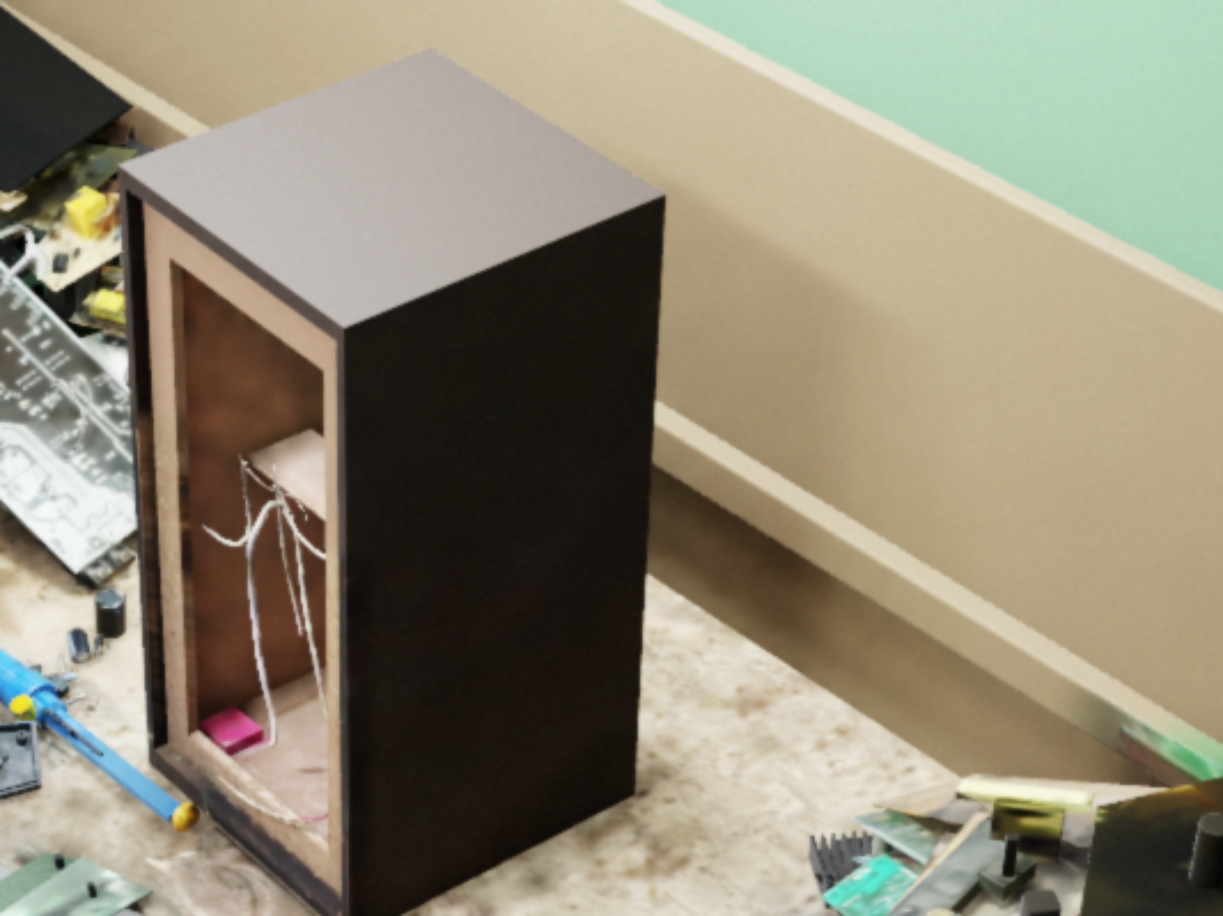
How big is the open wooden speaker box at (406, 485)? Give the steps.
True size ~ 50.3 cm
Edge pixels: (384, 64), (428, 902)
Size in pixels = sqrt((428 - 384)**2 + (902 - 64)**2) = 839 px
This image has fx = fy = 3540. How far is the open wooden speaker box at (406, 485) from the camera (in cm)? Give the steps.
Depth = focal length * true size / size in pixels = 3540 * 50.3 / 839 = 212.2 cm
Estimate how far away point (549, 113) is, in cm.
230.9
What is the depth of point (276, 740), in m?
2.200
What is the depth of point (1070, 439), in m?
2.061
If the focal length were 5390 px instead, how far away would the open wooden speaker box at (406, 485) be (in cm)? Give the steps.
Depth = focal length * true size / size in pixels = 5390 * 50.3 / 839 = 323.1 cm
